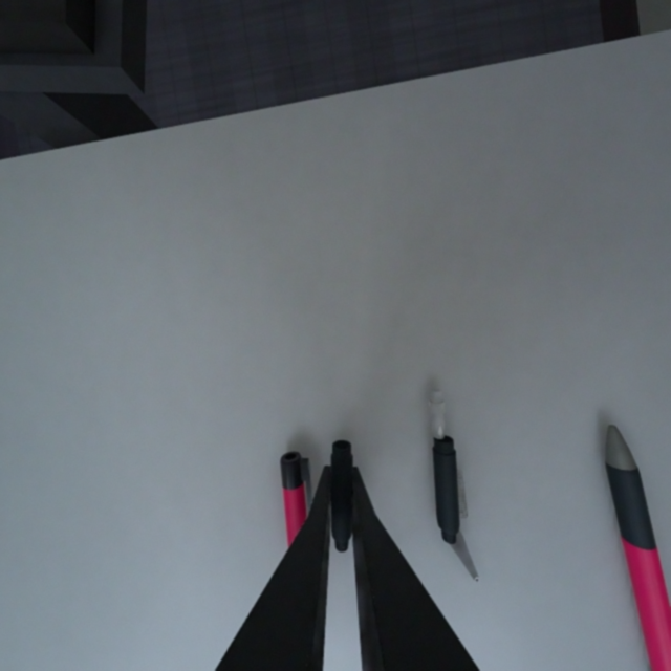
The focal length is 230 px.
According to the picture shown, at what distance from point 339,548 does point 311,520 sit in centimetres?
4.2

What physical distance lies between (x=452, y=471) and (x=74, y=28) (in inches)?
9.70

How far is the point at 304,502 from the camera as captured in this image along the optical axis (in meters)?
0.11

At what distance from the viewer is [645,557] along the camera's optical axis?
98 millimetres

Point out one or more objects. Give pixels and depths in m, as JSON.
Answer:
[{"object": "pink pen", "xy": [629, 484], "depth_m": 0.097}]

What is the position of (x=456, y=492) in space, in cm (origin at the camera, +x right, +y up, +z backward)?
(5.4, -7.0, -10.0)

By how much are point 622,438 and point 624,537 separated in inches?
1.87

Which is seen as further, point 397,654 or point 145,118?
point 145,118

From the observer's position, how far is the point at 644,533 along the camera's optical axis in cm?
9.7

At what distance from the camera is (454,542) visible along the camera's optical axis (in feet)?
0.34

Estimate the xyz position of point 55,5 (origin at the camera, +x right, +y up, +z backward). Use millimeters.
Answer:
(-113, 132, -90)

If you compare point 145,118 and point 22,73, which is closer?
point 22,73

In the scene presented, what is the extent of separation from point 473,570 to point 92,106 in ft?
1.19

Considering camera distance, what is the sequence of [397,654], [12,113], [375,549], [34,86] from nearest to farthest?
[397,654] → [375,549] → [34,86] → [12,113]

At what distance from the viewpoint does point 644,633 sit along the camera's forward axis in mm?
105

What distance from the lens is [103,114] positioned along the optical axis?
0.17 meters

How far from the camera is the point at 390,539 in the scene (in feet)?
0.22

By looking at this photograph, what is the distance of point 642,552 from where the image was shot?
0.322 feet
